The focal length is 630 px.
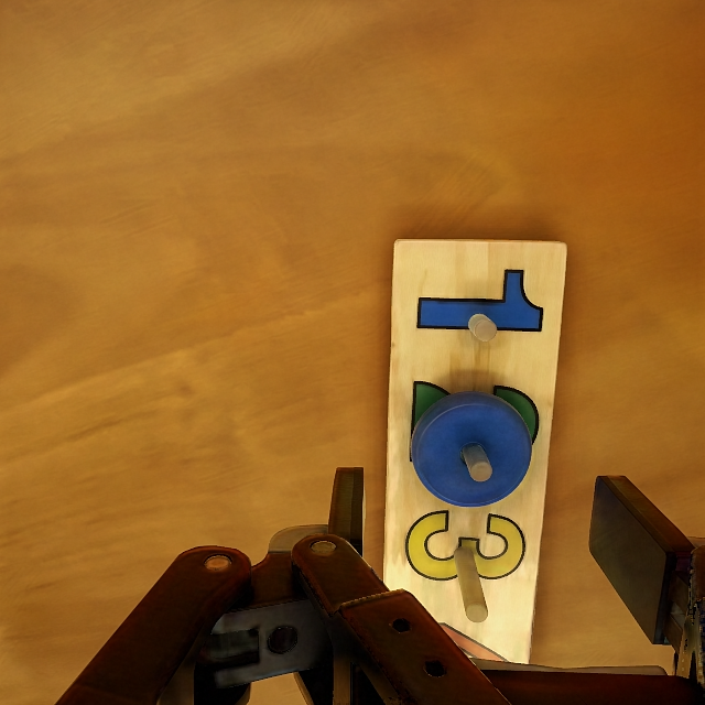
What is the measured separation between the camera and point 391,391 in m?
0.21

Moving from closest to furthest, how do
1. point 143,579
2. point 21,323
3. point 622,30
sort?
point 622,30 → point 21,323 → point 143,579

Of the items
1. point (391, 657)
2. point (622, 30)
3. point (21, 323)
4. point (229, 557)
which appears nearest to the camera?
point (391, 657)

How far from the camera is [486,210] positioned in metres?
0.20

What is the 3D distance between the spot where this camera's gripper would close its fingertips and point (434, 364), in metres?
0.05

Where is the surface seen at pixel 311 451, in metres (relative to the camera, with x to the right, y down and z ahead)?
(-0.015, 0.035, 0.225)

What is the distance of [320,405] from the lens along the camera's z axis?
22.0cm

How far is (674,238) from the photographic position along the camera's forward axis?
0.20 metres

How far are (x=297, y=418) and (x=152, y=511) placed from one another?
0.07m

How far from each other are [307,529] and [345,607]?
4.1 cm

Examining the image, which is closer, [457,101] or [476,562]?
[457,101]

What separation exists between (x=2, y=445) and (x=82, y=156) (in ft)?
0.35

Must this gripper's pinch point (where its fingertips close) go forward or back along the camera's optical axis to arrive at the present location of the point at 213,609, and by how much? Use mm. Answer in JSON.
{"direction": "back", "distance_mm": 67}

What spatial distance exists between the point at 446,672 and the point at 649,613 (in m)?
0.07

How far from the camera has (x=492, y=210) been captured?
20.4 centimetres

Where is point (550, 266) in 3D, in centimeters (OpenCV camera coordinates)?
(6.1, -2.7, 19.5)

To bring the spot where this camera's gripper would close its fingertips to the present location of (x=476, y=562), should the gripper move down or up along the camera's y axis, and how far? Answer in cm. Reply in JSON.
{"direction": "down", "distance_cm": 3.5}

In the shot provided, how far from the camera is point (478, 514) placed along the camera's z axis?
0.22m

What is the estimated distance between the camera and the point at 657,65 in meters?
0.19

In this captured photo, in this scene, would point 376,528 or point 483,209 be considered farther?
point 376,528

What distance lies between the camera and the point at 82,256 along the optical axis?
21.0 centimetres

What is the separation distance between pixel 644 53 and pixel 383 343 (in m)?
0.12

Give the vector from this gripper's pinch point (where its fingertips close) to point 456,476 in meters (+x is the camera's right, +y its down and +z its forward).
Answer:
(0.001, 0.001, 0.036)

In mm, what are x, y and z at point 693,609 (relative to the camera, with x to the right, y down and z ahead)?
(54, 41, 100)

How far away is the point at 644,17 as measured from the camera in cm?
18.9

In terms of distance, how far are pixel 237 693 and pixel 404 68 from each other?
0.17 metres
